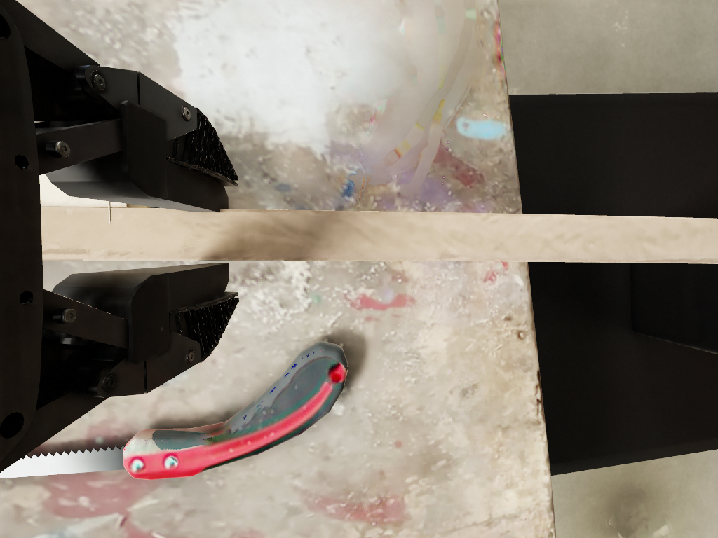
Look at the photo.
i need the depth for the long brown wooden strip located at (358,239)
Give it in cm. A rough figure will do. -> 19 cm
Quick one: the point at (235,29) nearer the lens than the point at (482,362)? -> yes
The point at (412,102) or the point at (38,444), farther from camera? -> the point at (412,102)
